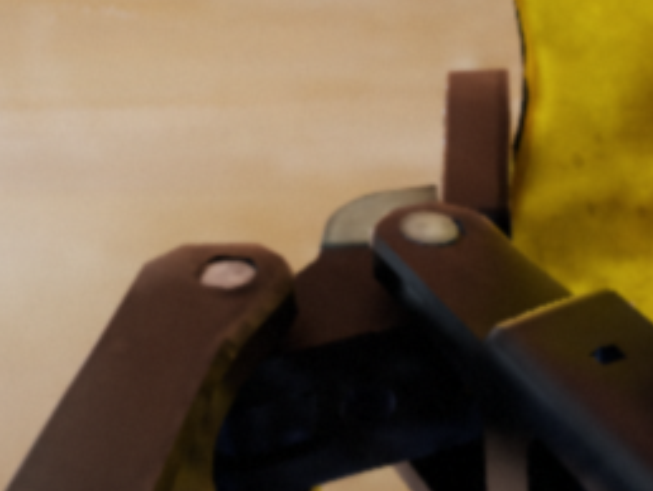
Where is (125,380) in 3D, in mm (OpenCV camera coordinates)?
(-15, 10, 106)

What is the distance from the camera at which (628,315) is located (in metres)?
0.098

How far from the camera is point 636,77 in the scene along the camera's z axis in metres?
0.134

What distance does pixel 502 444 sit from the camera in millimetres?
102

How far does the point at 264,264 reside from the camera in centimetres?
11.8

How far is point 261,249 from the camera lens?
12.0cm

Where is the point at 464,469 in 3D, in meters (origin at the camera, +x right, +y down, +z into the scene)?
(0.013, 0.021, 0.125)

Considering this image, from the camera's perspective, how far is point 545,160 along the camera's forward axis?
5.53 inches

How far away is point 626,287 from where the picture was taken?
149 mm

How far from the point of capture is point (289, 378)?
117 mm

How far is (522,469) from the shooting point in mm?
100
